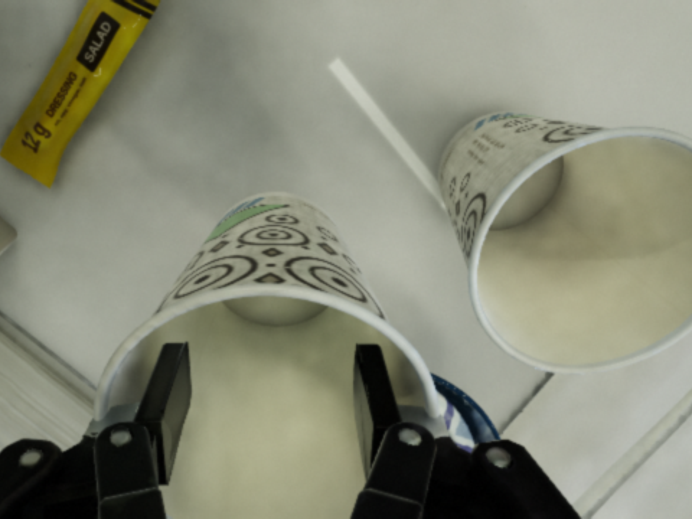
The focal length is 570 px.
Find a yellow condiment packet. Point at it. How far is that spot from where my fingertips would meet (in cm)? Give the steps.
Where the fingertips would meet: pixel (272, 361), depth: about 17.9 cm
Yellow condiment packet: pixel (33, 143), depth: about 27.9 cm
Forward = object depth - fingertip depth = 27.9 - 17.9 = 10.0 cm
Right of the fingertips: about -12.0 cm
Down from the fingertips: about -8.8 cm
Total distance = sqrt(forward^2 + right^2 + down^2) = sqrt(10.0^2 + (-12.0)^2 + (-8.8)^2) = 17.9 cm
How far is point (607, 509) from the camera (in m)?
0.385
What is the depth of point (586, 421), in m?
0.358
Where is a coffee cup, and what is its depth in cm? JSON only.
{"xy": [573, 277], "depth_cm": 24.9}
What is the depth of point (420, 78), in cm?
27.6
